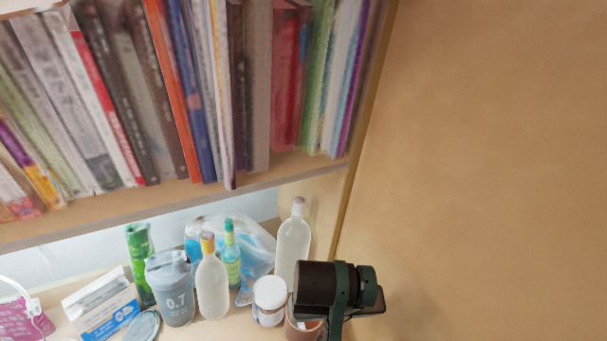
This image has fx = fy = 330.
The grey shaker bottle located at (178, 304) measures 3 inches across.
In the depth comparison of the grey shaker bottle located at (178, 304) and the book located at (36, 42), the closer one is the book.
